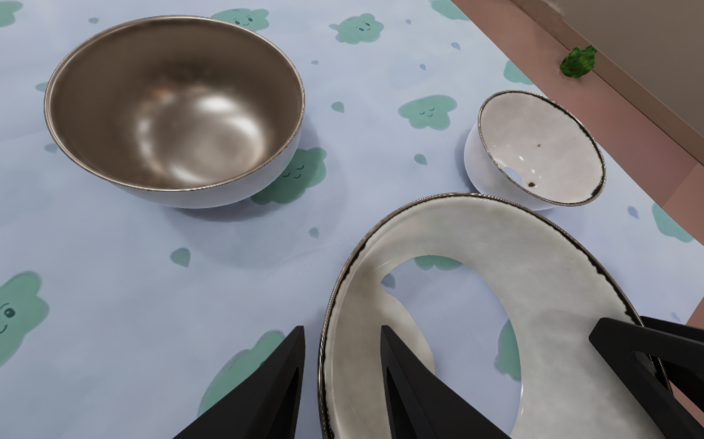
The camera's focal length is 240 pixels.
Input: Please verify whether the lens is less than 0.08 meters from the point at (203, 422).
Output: Yes.
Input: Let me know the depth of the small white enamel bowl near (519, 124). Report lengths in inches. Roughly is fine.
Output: Approx. 9 inches.
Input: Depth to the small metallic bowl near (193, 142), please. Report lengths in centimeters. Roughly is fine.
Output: Approx. 18 centimeters.
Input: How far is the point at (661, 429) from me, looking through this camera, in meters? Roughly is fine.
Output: Approx. 0.10 meters.
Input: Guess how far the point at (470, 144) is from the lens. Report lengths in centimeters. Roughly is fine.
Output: Approx. 20 centimeters.
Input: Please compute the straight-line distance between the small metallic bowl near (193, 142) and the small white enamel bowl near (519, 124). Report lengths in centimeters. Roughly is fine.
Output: Approx. 28 centimeters.
